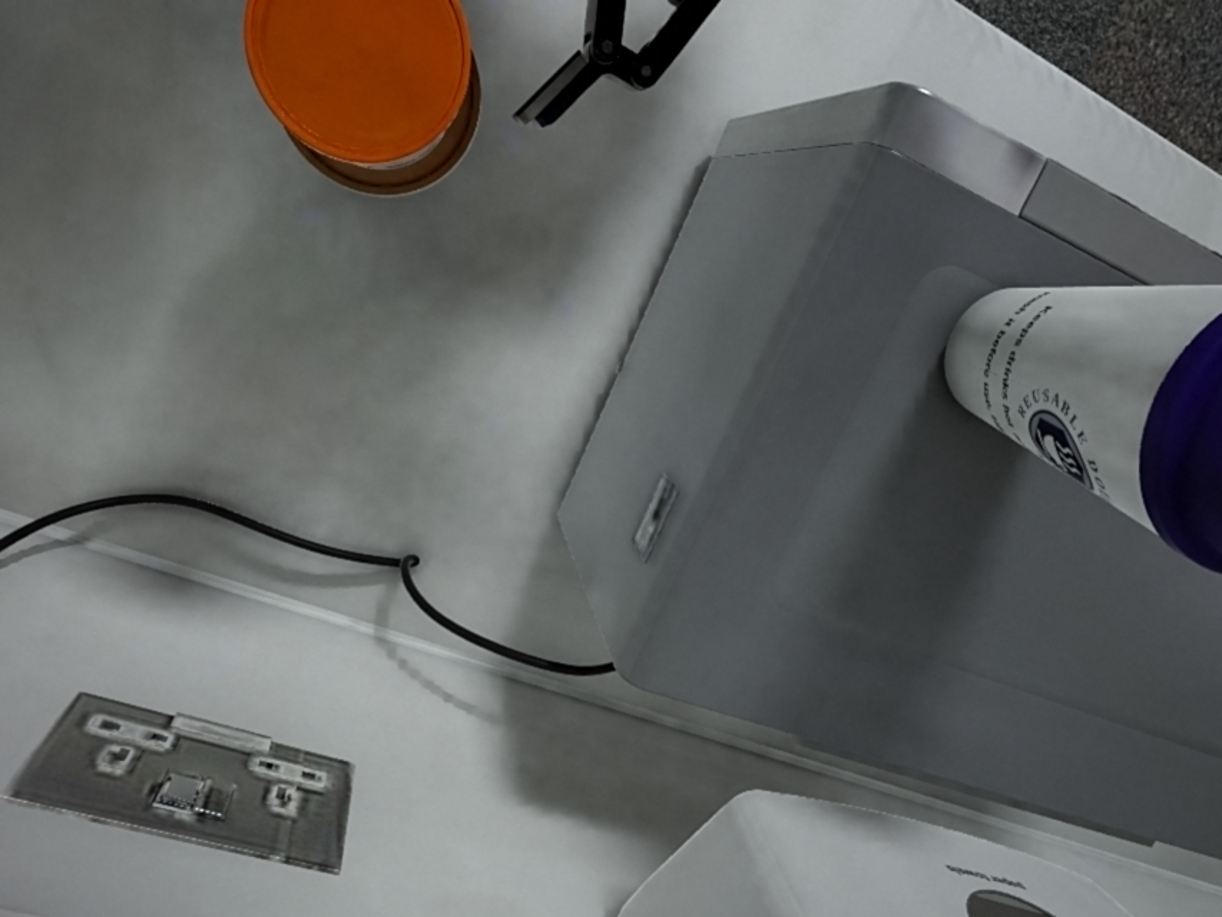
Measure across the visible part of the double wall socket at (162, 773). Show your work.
Actual size ~ 14.9 cm
Edge pixels: (34, 745), (349, 814)
Apparent size = sqrt((349 - 34)**2 + (814 - 745)**2) = 322 px
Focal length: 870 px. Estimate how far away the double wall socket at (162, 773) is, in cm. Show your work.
Depth = focal length * actual size / apparent size = 870 * 14.9 / 322 = 40.3 cm
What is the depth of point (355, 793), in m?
0.472
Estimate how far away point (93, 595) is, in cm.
53.7
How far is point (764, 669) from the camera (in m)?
0.425
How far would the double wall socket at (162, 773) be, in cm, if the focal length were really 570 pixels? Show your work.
Depth = focal length * actual size / apparent size = 570 * 14.9 / 322 = 26.4 cm
